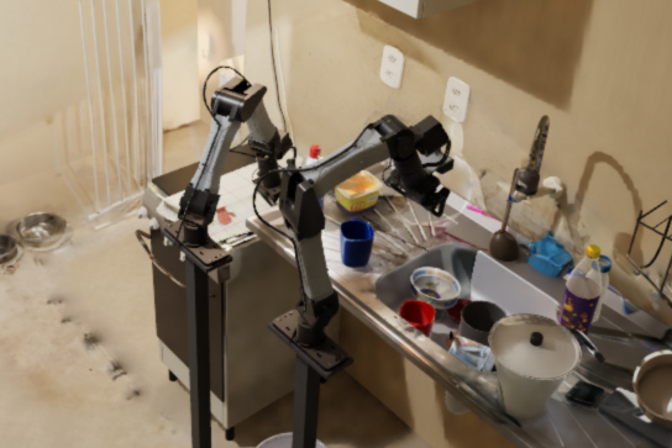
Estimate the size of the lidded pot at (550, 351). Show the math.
Physical span ~ 18.6 cm
Edge pixels: (491, 346), (579, 346)
Span in the image = 579 - 491 = 88 px
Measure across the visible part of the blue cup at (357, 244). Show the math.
Physical span ~ 12.6 cm
Edge pixels: (357, 218), (357, 267)
Span in the image = 267 - 218 = 49 px
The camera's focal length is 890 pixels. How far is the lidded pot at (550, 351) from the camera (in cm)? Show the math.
Depth = focal length * physical span / span in the image = 890 * 18.6 / 88 = 188.1 cm
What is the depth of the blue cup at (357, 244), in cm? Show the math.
Depth = focal length * physical span / span in the image = 890 * 12.6 / 49 = 228.9 cm
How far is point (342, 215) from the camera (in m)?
2.483
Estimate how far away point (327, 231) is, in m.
2.415
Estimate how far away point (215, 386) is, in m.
2.850
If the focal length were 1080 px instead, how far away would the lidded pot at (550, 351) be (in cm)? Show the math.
Depth = focal length * physical span / span in the image = 1080 * 18.6 / 88 = 228.3 cm
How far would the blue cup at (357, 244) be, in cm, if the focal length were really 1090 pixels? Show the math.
Depth = focal length * physical span / span in the image = 1090 * 12.6 / 49 = 280.3 cm
